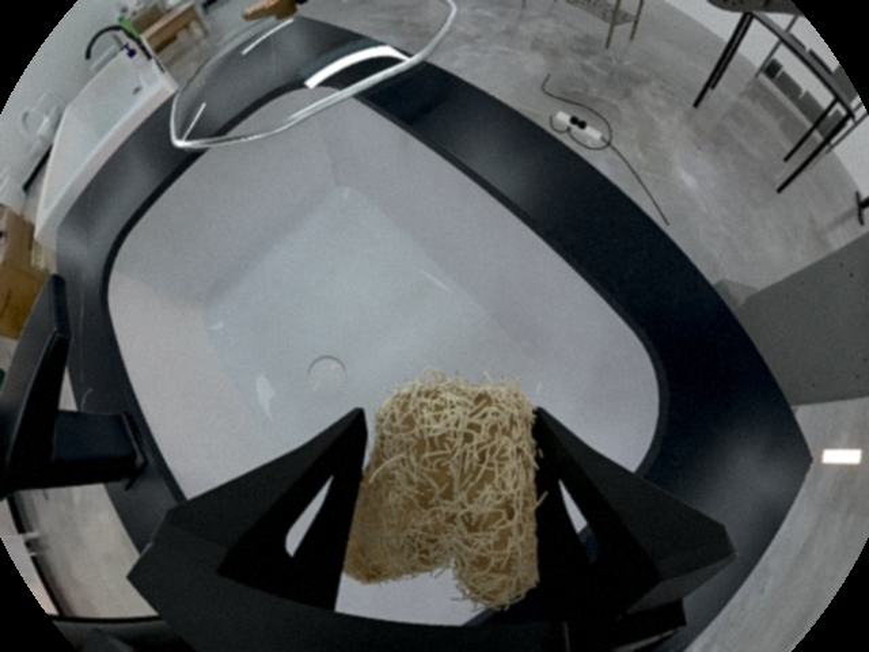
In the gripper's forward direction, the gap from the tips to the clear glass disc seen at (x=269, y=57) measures 17 cm.
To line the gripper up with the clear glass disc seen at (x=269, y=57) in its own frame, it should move 15 cm to the left and 19 cm up.
